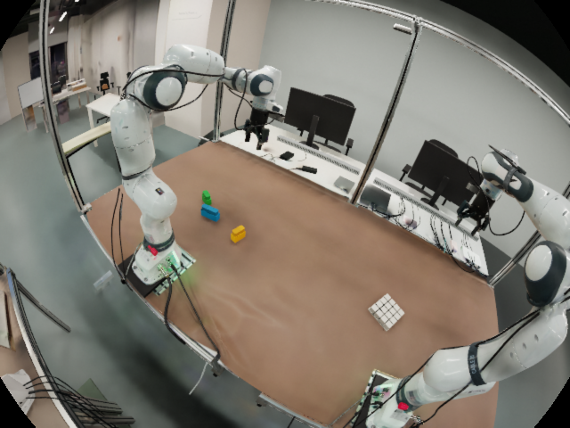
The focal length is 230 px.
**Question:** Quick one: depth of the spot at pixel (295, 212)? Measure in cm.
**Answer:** I'd say 123.2 centimeters.

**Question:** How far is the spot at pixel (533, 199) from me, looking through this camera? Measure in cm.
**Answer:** Maybe 29.2 centimeters.

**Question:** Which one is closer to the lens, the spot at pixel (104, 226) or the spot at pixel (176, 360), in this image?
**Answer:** The spot at pixel (104, 226), it seems.

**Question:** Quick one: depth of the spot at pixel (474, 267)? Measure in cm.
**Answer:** Depth: 117.8 centimeters.

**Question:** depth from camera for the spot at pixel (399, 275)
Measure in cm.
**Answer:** Approximately 101.6 centimeters.

